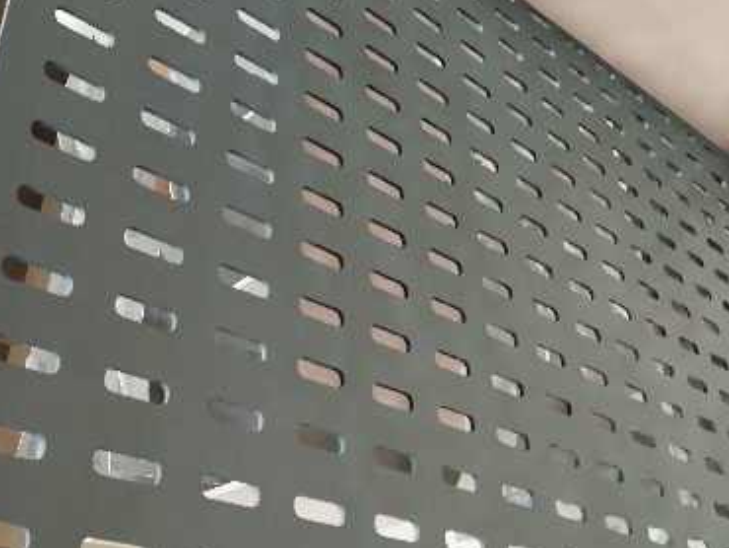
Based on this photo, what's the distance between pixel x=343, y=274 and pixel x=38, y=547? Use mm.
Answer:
105 mm
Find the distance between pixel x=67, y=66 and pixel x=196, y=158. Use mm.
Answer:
35 mm
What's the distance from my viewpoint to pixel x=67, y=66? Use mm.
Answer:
190 mm
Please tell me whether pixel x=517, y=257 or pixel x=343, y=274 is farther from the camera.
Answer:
pixel x=517, y=257
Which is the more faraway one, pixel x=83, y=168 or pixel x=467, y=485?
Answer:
pixel x=467, y=485
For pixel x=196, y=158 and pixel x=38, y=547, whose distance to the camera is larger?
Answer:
pixel x=196, y=158
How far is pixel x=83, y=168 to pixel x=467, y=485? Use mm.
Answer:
196 mm
